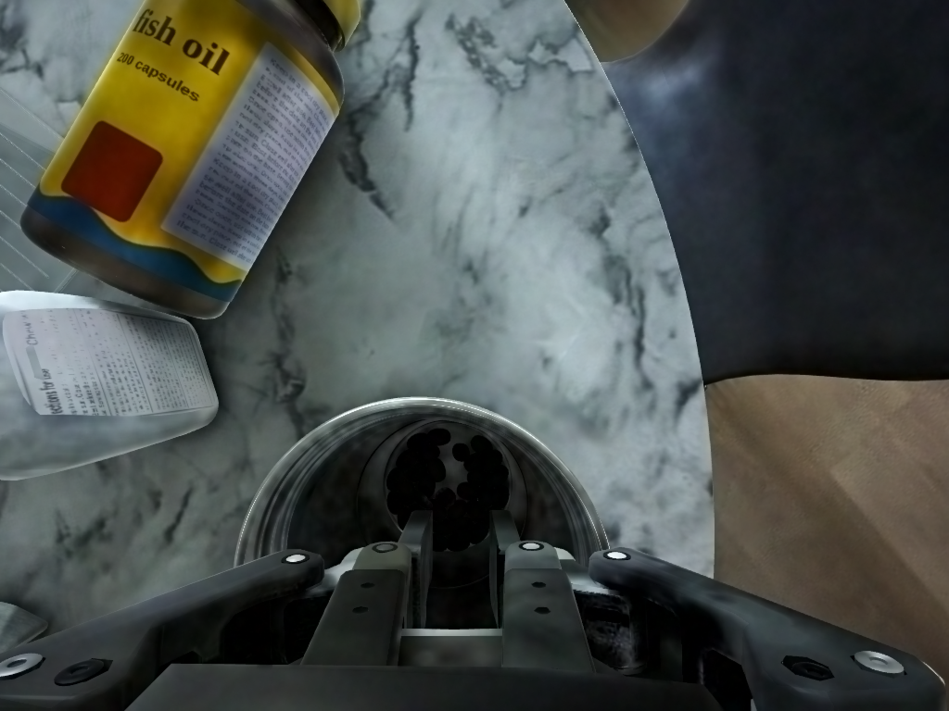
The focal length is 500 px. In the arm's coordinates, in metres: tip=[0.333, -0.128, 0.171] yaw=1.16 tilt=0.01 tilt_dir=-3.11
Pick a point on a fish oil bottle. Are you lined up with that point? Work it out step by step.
Fish oil bottle: at (181, 81)
Going straight down, the gripper lands at: (467, 486)
Error right in the picture ~ -0.101 m
Error up in the picture ~ 0.159 m
Picture right, in the arm's axes = (cos(yaw), sin(yaw)) = (cos(1.16), sin(1.16)) = (0.399, 0.917)
Picture up, in the arm's axes = (-sin(yaw), cos(yaw)) = (-0.917, 0.399)
Move = error right * picture right + error up * picture up = -0.101 * (0.399, 0.917) + 0.159 * (-0.917, 0.399) = (-0.186, -0.029) m
New position = tip + move = (0.333, -0.128) + (-0.186, -0.029) = (0.147, -0.157) m
Length of the move = sqrt((-0.186)**2 + (-0.029)**2) = 0.188 m
Lined up (within 0.02 m)? 0.188 >= 0.02, so no
